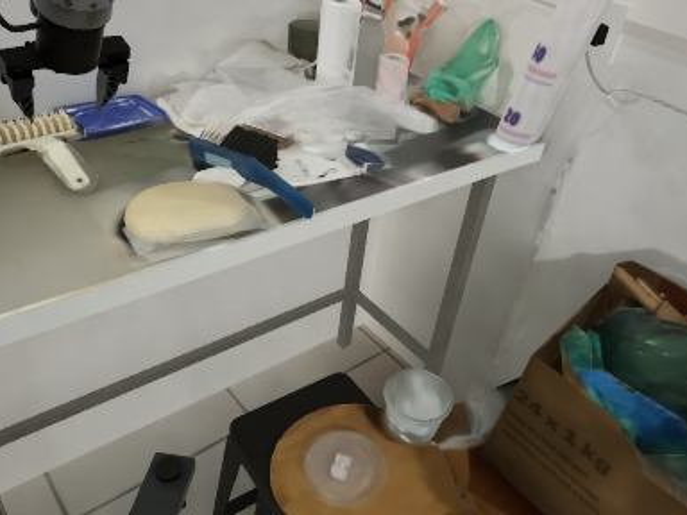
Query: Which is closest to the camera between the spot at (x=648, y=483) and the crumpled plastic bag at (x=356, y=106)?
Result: the spot at (x=648, y=483)
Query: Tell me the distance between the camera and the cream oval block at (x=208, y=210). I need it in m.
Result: roughly 0.720 metres
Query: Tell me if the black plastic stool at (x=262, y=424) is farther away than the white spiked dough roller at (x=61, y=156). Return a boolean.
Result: true
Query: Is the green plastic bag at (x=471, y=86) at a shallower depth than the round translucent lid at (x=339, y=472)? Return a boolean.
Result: false
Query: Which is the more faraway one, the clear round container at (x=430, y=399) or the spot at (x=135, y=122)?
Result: the clear round container at (x=430, y=399)
